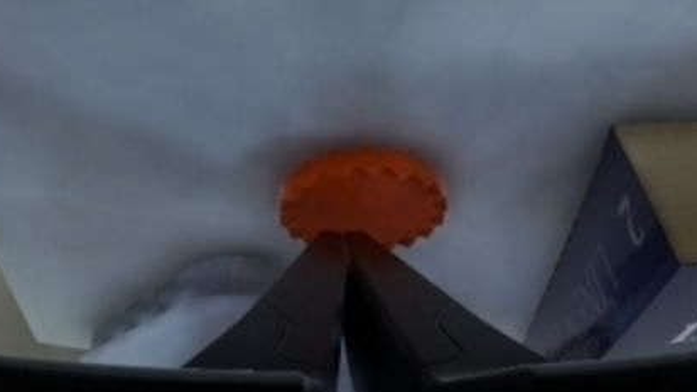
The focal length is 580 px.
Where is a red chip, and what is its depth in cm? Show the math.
Position in the image: (383, 190)
Edges: (280, 191), (447, 201)
Size in pixels = √((447 - 280)² + (201 - 191)²) = 167 px
Actual size ≈ 3.1 cm
Depth = focal length × actual size / size in pixels = 580 × 3.1 / 167 = 10.8 cm
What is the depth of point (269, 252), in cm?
13.6
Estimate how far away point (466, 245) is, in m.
0.135
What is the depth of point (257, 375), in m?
0.036
